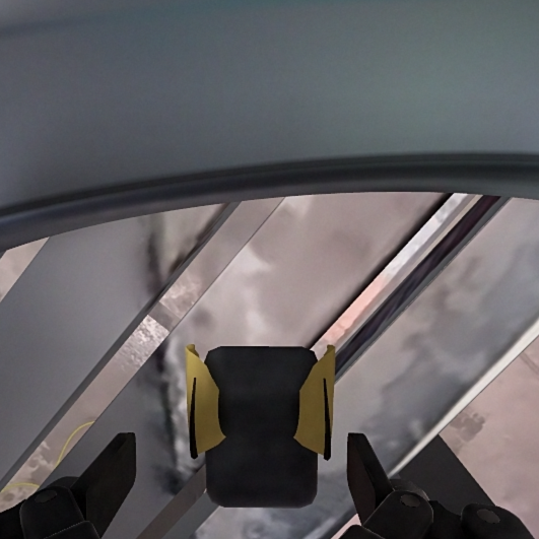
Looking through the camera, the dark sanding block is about 145 mm away.
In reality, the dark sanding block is 59 mm wide.
